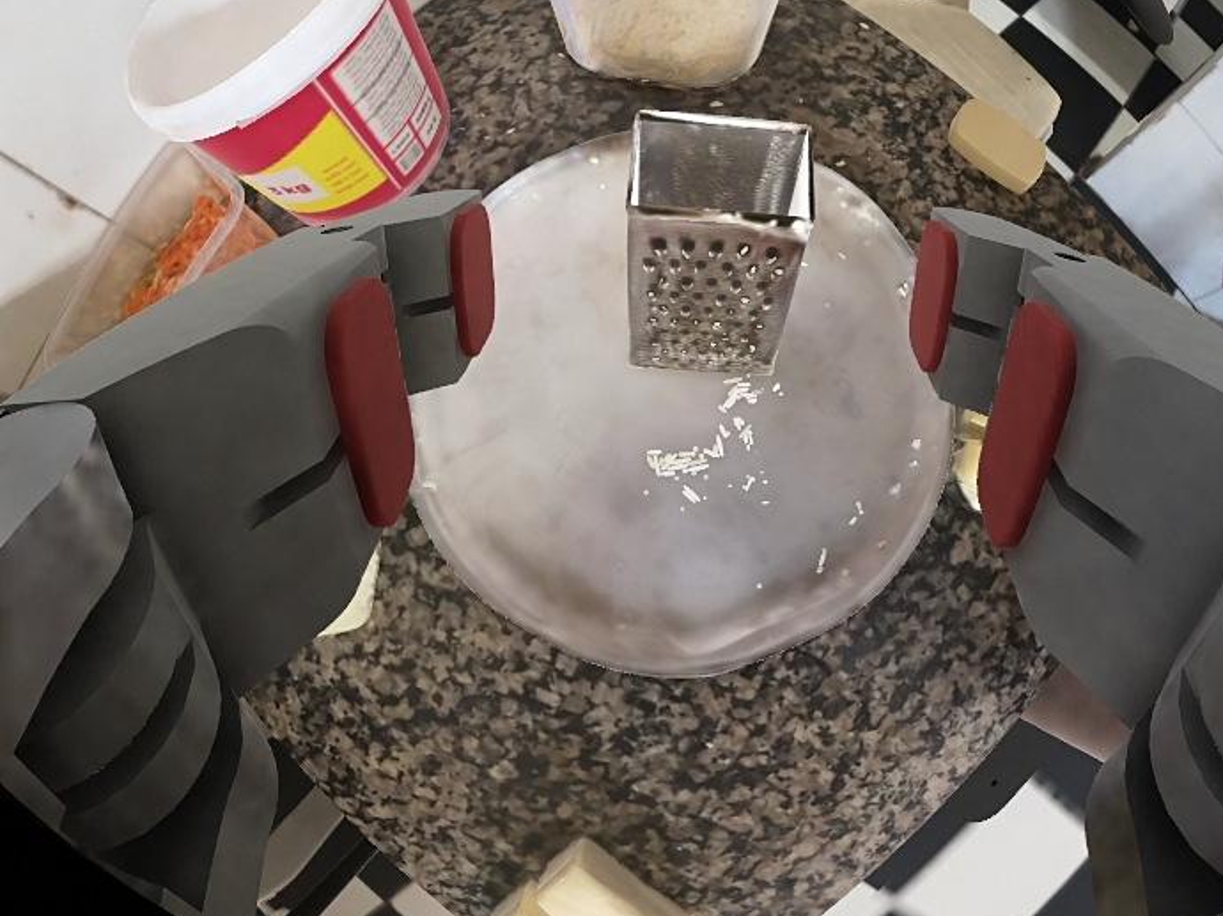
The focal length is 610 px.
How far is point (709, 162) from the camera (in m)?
0.239
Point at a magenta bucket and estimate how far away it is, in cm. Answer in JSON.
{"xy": [238, 31], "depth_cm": 29.6}
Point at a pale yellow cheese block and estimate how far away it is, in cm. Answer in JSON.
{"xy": [973, 140], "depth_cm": 38.4}
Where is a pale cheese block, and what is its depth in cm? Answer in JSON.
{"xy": [619, 904], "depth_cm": 28.8}
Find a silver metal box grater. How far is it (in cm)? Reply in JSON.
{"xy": [708, 294], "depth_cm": 26.5}
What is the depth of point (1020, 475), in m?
0.066
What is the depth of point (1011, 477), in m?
0.070
